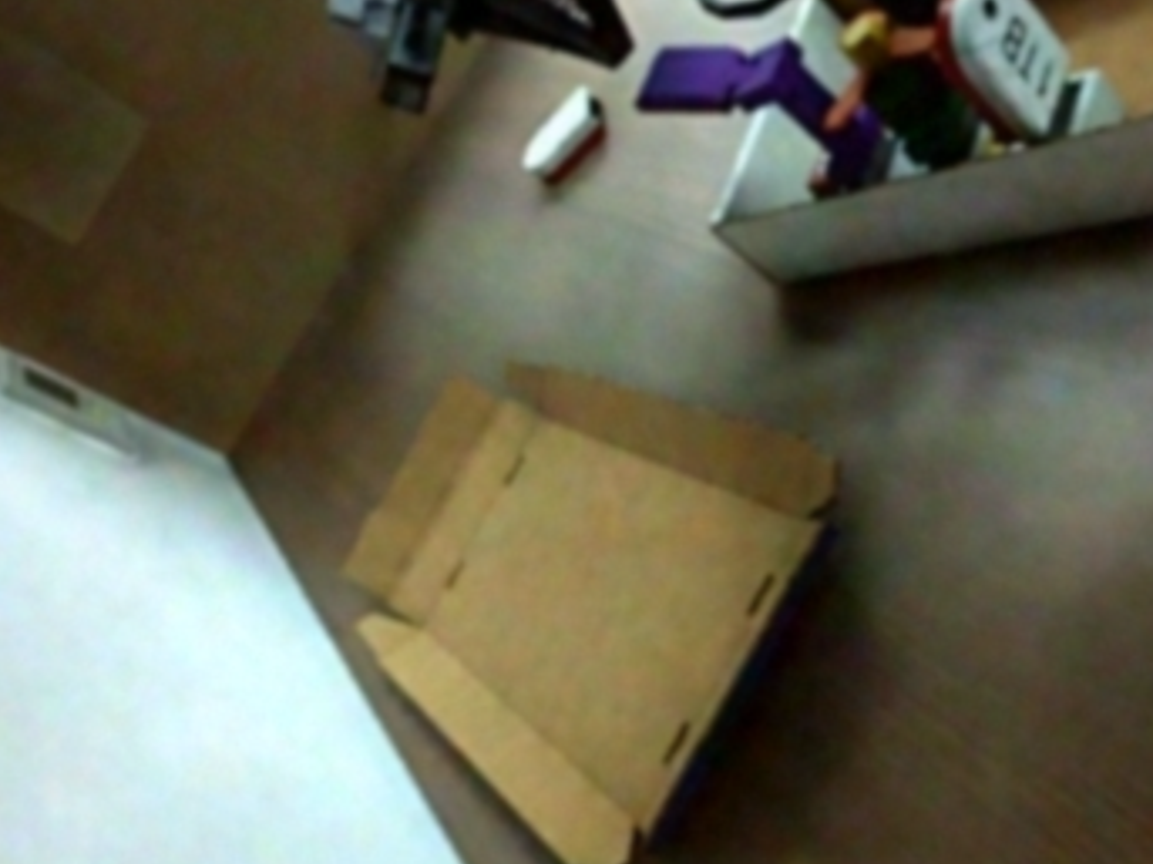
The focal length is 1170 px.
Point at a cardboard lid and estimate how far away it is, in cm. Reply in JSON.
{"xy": [643, 596], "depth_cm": 67.7}
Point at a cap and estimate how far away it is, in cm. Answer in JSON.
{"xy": [569, 129], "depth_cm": 99.2}
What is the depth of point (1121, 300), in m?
0.518
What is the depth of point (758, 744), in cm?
56.5
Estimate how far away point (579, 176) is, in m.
1.003
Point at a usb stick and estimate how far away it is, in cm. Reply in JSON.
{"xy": [1006, 79], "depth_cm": 50.8}
